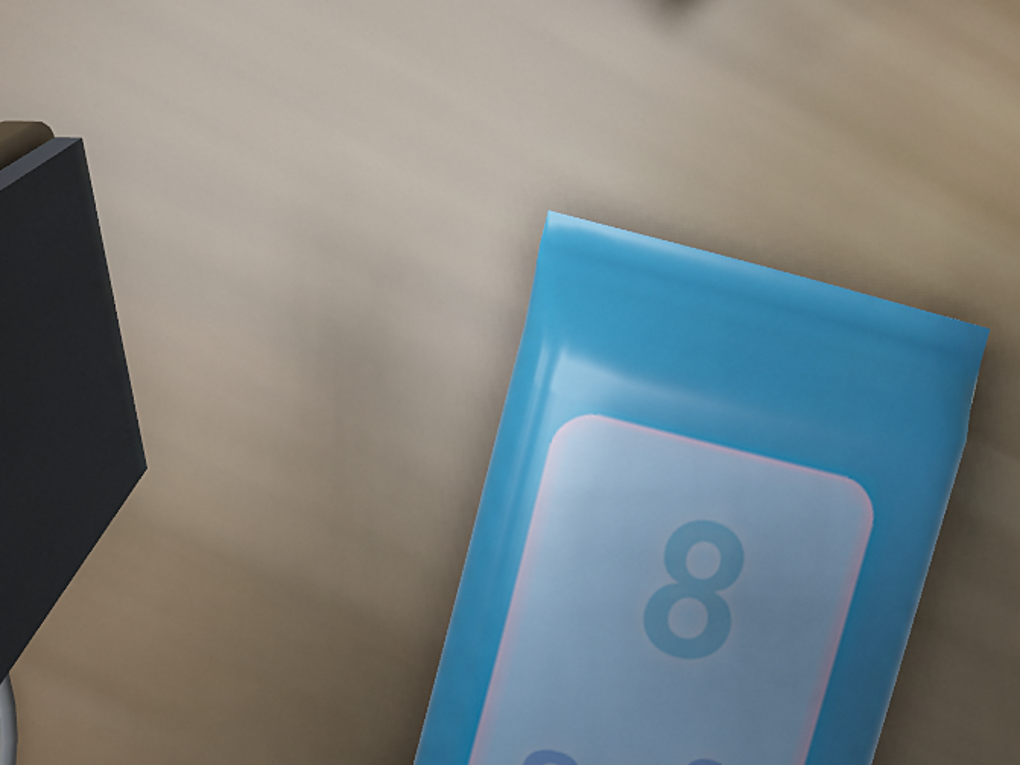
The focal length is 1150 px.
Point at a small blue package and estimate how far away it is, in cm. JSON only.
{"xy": [639, 496], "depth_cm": 13.0}
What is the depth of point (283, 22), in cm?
14.2
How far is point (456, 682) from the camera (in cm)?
13.2
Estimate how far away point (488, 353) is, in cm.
14.8
